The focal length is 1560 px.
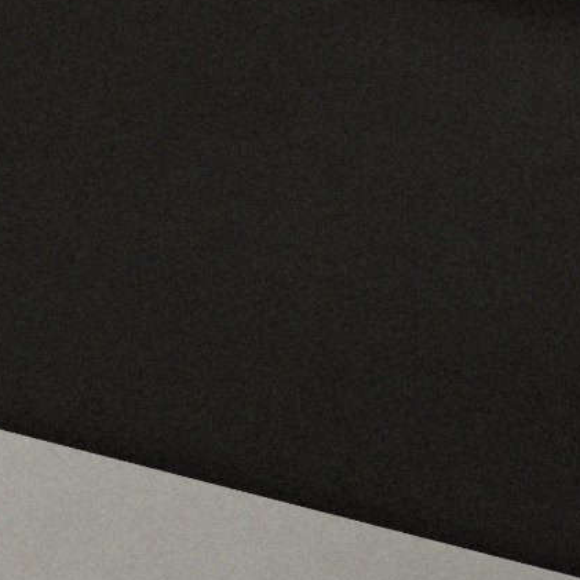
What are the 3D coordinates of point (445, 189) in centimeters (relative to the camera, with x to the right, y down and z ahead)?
(1.6, -1.0, 16.1)

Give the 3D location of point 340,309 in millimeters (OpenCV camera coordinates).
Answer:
(5, 2, 150)

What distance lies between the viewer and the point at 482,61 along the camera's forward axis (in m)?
0.175

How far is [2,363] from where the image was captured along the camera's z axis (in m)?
0.145

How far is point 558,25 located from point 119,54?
49 mm

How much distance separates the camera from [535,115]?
0.169 m

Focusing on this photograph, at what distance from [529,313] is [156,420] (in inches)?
1.47

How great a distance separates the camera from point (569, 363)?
0.145 m

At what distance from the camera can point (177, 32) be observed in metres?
0.178

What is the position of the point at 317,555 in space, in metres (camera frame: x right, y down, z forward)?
(0.002, 0.021, 0.124)

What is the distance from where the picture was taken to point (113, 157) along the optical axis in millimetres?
164

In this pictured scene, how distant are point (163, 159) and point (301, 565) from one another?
0.184 feet

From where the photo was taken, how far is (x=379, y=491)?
0.135m

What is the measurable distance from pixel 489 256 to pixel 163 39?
0.048 metres

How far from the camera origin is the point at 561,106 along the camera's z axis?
0.558ft

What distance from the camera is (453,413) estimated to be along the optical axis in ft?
0.464
